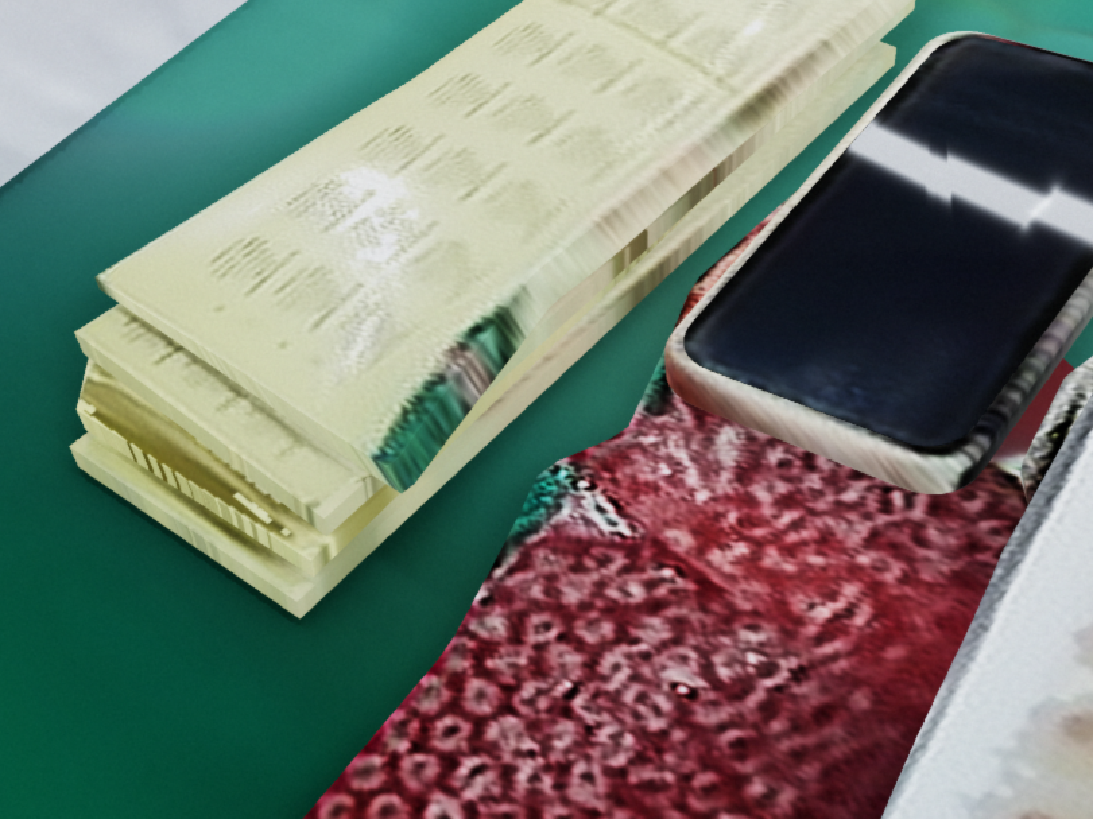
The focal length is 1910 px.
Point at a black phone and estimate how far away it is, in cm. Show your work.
Position in the image: (929, 189)
Edge pixels: (823, 161), (1075, 340)
Apparent span = sqrt((1075 - 823)^2 + (340 - 161)^2) = 309 px
Physical span: about 8.3 cm
Depth = focal length * physical span / apparent span = 1910 * 8.3 / 309 = 51.3 cm
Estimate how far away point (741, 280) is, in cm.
48.6
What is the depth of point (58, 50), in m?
0.62
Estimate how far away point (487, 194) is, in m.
0.49
